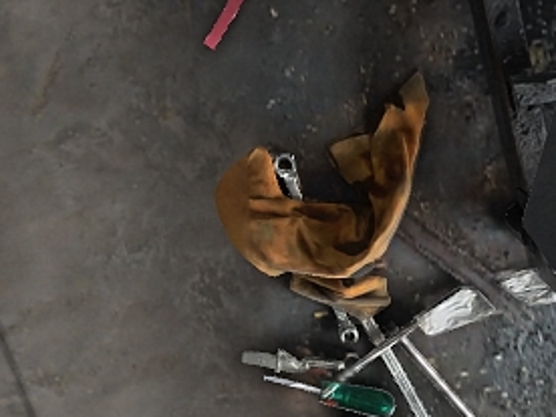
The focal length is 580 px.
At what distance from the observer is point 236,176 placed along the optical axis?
576 millimetres

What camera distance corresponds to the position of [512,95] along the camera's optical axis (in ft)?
1.595

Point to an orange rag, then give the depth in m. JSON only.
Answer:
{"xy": [299, 234], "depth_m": 0.579}

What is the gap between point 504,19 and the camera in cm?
46.4

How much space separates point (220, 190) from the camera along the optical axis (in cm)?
58.2

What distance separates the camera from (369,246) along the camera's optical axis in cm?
57.7

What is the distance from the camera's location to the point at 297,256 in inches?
23.15

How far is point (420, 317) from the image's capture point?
2.067 feet

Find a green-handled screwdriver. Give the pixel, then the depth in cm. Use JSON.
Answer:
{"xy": [355, 401], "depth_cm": 64.2}

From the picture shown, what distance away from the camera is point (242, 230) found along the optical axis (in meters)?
0.592

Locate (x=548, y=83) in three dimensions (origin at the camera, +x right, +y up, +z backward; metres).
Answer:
(0.212, 0.103, -0.475)

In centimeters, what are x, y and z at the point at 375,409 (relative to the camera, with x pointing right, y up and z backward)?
(9.4, -19.8, -64.3)
